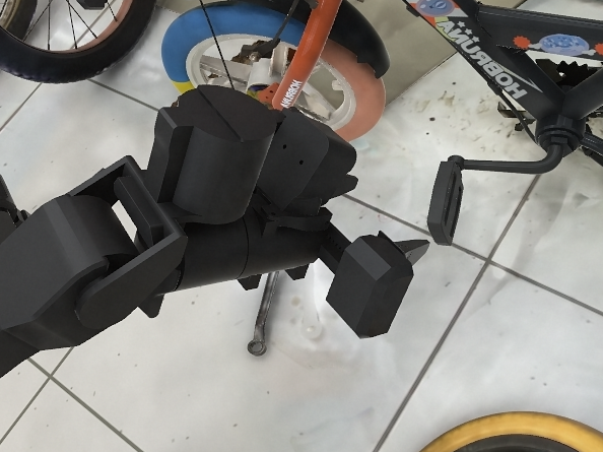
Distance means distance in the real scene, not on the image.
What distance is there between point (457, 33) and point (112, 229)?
40.3 centimetres

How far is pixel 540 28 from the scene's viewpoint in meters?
0.620

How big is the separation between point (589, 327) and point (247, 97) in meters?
0.486

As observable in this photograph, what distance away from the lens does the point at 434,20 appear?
0.644m

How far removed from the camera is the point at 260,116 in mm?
399

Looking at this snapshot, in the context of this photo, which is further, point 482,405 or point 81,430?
point 81,430

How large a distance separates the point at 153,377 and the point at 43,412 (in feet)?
0.495

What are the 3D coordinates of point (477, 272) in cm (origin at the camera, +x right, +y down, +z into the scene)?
(19.8, 5.2, 78.4)

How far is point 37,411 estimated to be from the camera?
34.18 inches

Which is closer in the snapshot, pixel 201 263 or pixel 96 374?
pixel 201 263

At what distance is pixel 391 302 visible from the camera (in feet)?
1.483

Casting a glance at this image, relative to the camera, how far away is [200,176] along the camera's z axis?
15.16 inches

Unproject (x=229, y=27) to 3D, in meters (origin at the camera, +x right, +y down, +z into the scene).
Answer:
(-0.074, -0.206, 0.718)

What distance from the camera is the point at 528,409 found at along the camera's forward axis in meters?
0.702

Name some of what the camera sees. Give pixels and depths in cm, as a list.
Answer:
- small black bicycle (314, 27): 65.5 cm
- metal wrench (259, 335): 81.6 cm

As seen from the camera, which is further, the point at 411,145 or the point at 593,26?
the point at 411,145

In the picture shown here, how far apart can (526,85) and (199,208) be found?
42.6 centimetres

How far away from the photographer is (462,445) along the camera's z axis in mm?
663
